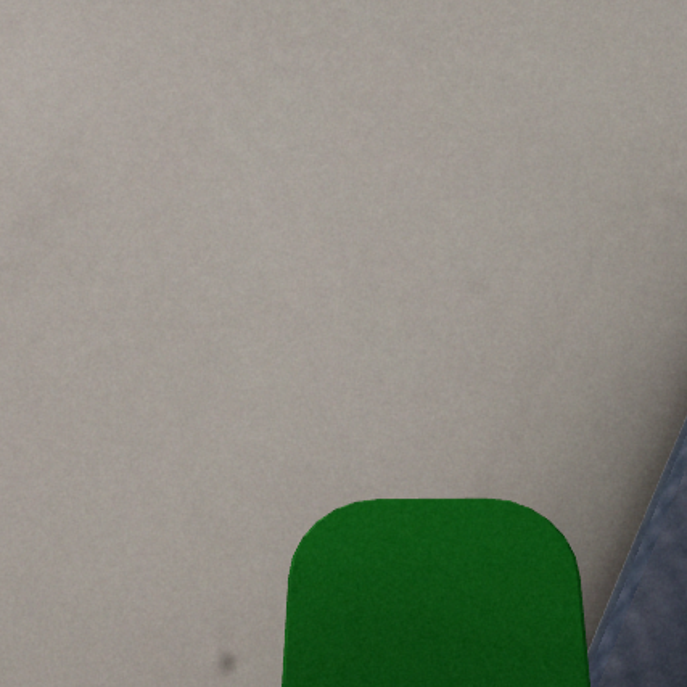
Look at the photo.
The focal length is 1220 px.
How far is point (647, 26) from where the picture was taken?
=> around 316 millimetres
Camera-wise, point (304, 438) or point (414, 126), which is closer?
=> point (304, 438)
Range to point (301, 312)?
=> around 279 millimetres
